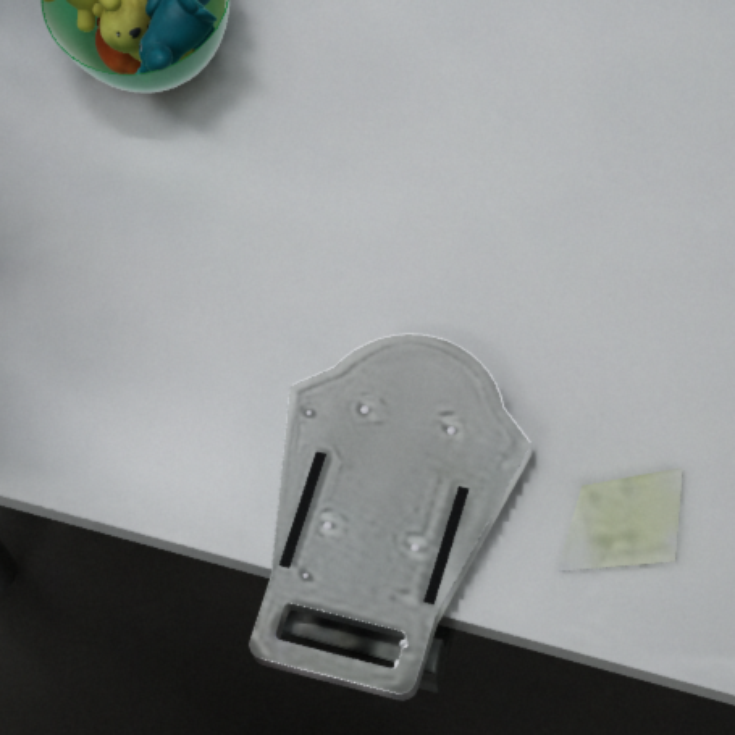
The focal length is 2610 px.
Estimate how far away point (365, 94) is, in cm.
213.0
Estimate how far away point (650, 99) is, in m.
2.115
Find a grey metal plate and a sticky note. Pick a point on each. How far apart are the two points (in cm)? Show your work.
Grey metal plate: pixel (394, 428), depth ≈ 200.6 cm
Sticky note: pixel (621, 530), depth ≈ 198.5 cm
Gap across the image ≈ 18.9 cm
Depth gap = 200.6 − 198.5 = 2.1 cm
Straight-line distance = √(gap across the image² + depth gap²) = √(18.9² + 2.1²) = 19.0 cm
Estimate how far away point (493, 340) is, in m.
2.048
